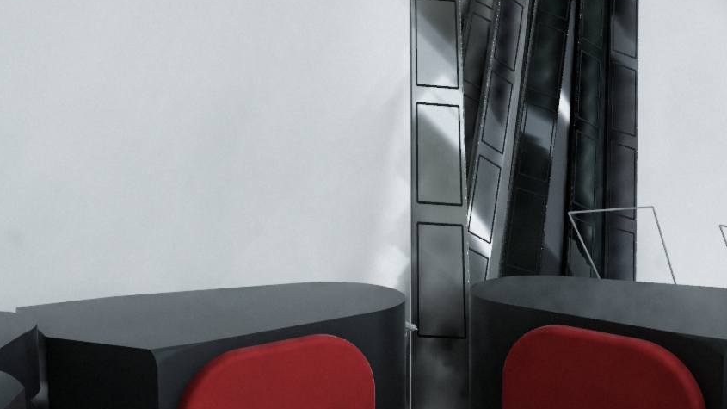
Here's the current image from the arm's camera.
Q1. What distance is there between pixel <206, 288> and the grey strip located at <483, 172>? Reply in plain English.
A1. Taking depth into account, pixel <206, 288> and the grey strip located at <483, 172> are 3.0 in apart.

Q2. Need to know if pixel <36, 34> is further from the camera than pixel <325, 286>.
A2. yes

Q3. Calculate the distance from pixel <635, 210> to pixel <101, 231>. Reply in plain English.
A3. The Euclidean distance from pixel <635, 210> to pixel <101, 231> measures 5.5 in.

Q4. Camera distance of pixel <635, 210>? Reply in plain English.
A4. From the lens, pixel <635, 210> is about 9.9 in away.

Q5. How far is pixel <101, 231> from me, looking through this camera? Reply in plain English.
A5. The camera is separated from pixel <101, 231> by 7.7 in.

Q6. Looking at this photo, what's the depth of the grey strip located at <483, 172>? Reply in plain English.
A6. Seen from the camera, the grey strip located at <483, 172> lies at a depth of 9.2 in.

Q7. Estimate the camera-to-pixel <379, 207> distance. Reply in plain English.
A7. The distance from the camera to pixel <379, 207> is 8.8 in.

